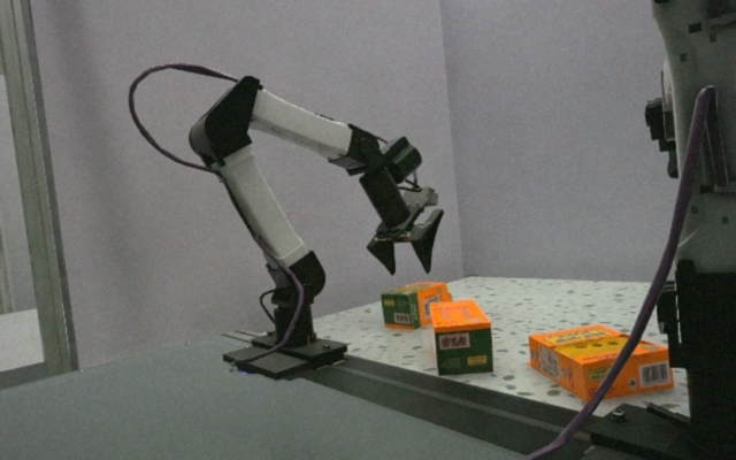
Input: Estimate, in the real 3D scene, the distance from point (512,85) to the orange sponge box located at (457,328). Reply in plain English.
Output: Just about 92.5 cm.
Input: Check whether the distance from the camera to point (512,85) exceeds 98 cm.
Output: yep
Input: Estimate the camera's range to the orange sponge box located at (457,328). Reply in plain English.
Output: About 64.5 cm from the camera.
Input: How far into the scene is point (36,192), counting from the camera? Reply in plain English.
Output: It's 99.5 cm away.
